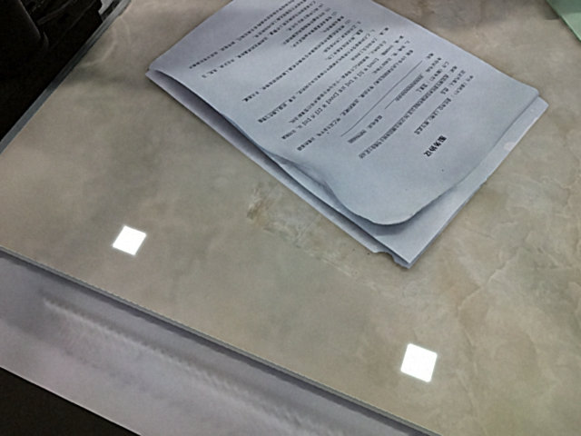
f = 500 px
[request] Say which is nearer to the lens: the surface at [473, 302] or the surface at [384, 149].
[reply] The surface at [473, 302].
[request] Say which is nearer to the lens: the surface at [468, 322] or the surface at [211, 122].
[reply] The surface at [468, 322].
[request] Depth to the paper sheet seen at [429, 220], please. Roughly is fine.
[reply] 15 inches.
